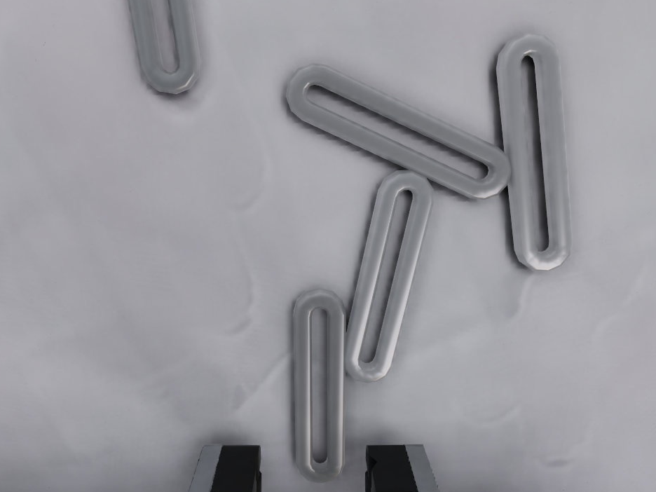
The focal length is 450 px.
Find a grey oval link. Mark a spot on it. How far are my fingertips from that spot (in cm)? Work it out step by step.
Where the fingertips would meet: pixel (313, 461), depth ≈ 12.2 cm
Grey oval link: pixel (511, 59), depth ≈ 10.6 cm
Forward = object depth - fingertip depth = 10.6 - 12.2 = -1.6 cm
Right of the fingertips ≈ 4.6 cm
Down from the fingertips ≈ -10.3 cm
Straight-line distance = √(forward² + right² + down²) = √((-1.6)² + 4.6² + (-10.3)²) = 11.4 cm
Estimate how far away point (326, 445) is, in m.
0.13
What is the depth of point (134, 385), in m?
0.13
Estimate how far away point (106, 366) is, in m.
0.13
